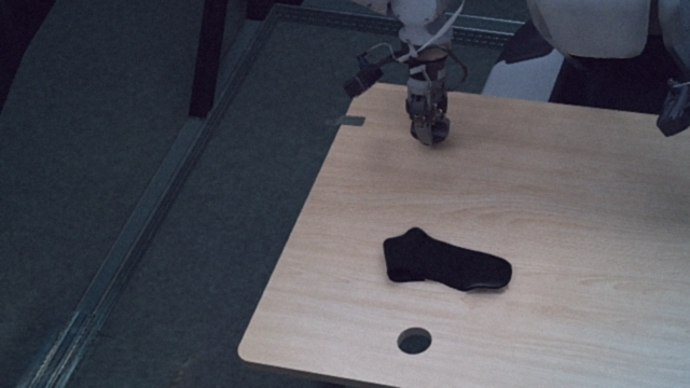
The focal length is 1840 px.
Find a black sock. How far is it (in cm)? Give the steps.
Location: (430, 260)
Edge pixels: (383, 251), (512, 269)
Apparent span = sqrt((512 - 383)^2 + (269 - 251)^2) = 130 px
Physical span: about 19.1 cm
Depth = focal length * physical span / apparent span = 1840 * 19.1 / 130 = 270.3 cm
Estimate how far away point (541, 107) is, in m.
2.916
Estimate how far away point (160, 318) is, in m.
3.601
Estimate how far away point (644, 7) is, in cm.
273.4
